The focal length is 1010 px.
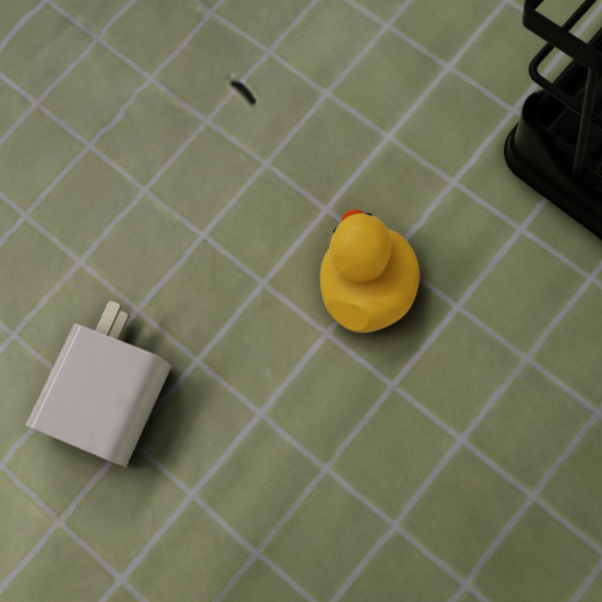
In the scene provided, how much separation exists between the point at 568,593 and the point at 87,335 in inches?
9.33

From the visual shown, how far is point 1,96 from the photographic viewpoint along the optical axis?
52.9 cm

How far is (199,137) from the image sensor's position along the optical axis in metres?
0.507

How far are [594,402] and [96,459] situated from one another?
22.7cm

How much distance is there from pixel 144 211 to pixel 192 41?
96mm

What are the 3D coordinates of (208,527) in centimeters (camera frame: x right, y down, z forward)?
(-4.1, 10.1, 45.1)

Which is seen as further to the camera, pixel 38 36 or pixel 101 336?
pixel 38 36

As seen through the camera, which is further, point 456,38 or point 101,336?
point 456,38

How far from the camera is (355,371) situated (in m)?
0.462

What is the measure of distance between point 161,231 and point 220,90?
80 mm

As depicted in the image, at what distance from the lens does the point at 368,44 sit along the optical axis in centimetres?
50.9

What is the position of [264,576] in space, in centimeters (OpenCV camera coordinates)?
(-1.6, 12.0, 44.3)

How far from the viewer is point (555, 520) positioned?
1.421 feet

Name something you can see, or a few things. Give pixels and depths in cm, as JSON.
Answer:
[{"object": "black dish rack", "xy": [584, 53], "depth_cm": 35.6}, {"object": "white cube", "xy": [91, 409], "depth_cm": 44.5}, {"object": "yellow rubber duck", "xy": [380, 270], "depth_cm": 44.3}]

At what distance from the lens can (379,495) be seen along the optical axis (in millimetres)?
446

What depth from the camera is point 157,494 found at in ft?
1.506

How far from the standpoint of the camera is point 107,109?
0.519 metres

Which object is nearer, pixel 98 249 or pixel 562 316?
pixel 562 316
